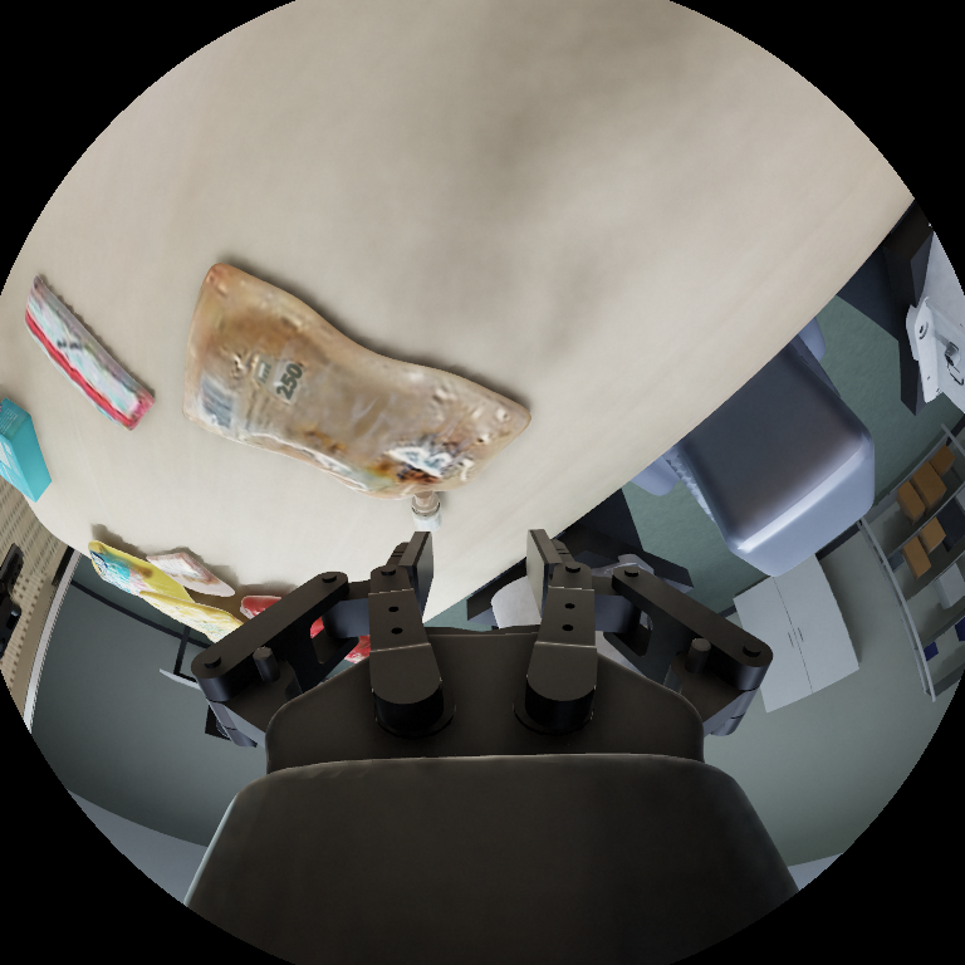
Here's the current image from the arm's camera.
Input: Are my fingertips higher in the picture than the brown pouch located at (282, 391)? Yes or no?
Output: no
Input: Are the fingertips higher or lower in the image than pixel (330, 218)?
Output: lower
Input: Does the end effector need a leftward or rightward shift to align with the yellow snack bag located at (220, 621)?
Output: left
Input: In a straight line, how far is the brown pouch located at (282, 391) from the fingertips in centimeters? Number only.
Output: 12
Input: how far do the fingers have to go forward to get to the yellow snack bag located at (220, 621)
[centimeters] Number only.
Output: 13
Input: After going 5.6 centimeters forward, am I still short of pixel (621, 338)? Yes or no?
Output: no
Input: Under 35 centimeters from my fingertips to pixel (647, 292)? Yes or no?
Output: yes
